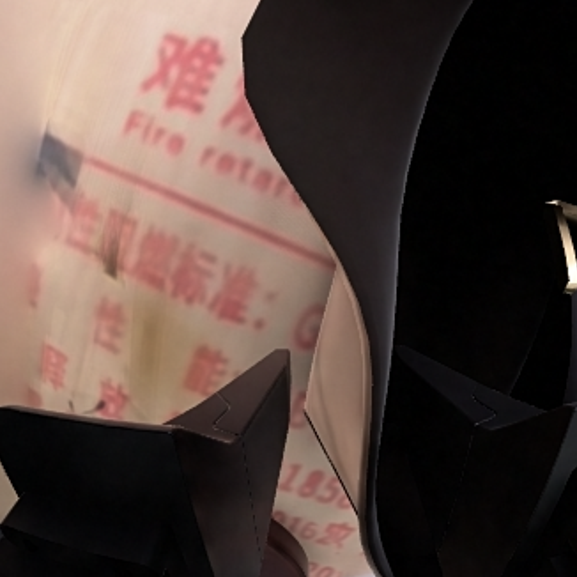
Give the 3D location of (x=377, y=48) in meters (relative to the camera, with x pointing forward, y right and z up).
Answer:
(0.065, 0.017, 0.045)

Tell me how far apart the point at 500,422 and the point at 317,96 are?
61 millimetres

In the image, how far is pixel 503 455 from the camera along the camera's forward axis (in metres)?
0.049

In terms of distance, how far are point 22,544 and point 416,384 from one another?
79 mm

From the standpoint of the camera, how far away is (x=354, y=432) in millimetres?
123

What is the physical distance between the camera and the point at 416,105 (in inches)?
3.16

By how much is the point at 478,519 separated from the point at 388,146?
7.1 cm

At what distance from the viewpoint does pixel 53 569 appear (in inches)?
1.45

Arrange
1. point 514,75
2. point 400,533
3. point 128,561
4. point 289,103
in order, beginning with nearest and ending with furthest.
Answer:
point 128,561
point 289,103
point 400,533
point 514,75

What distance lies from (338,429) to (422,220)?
0.301ft

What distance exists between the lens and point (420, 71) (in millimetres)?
76

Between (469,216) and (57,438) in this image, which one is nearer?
(57,438)

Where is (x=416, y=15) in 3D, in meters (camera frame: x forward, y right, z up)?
(0.067, 0.027, 0.057)

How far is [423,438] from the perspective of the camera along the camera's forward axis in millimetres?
80

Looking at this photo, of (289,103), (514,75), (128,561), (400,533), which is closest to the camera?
(128,561)

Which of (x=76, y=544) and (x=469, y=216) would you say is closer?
(x=76, y=544)

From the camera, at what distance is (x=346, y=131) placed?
2.52 inches

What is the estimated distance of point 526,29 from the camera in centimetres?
14.2

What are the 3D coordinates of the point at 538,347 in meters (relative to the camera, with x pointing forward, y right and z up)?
(0.180, 0.130, -0.033)

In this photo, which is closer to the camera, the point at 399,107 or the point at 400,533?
the point at 399,107

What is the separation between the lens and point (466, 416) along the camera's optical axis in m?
0.061

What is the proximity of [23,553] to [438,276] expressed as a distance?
0.180 m

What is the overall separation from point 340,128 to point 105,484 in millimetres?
63
